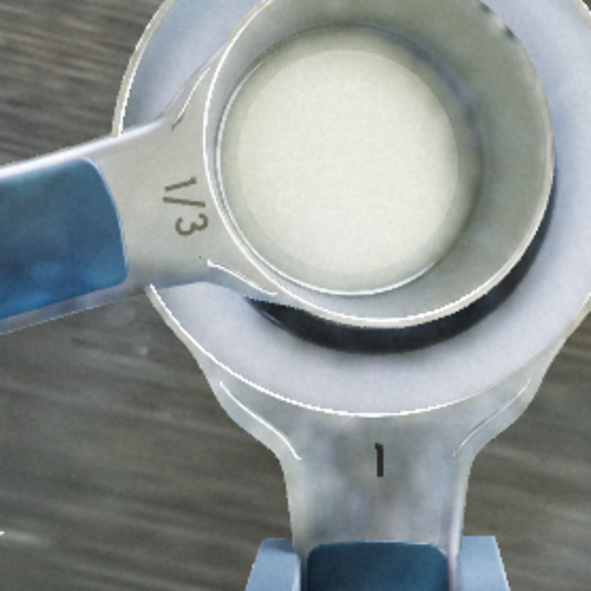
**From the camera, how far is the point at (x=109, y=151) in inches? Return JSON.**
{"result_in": 6.1}

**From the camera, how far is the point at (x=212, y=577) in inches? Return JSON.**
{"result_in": 10.3}

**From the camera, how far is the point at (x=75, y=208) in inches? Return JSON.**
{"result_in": 6.0}

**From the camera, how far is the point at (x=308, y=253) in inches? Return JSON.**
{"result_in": 7.4}

